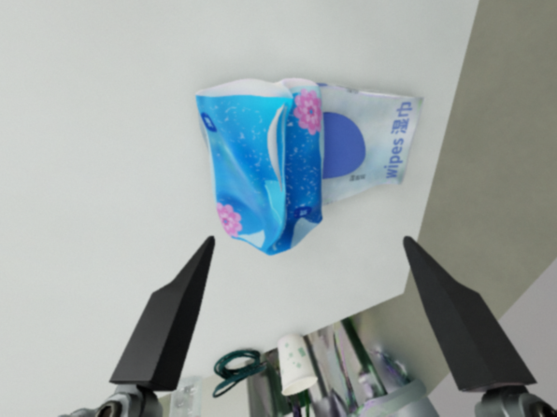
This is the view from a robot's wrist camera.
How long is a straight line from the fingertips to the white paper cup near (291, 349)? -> 44.3 cm
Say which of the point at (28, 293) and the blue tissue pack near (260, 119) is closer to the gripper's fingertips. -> the blue tissue pack near (260, 119)
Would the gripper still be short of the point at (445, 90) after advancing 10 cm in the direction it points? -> yes
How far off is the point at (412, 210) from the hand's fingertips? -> 29.9 cm
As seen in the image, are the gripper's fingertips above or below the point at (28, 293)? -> above
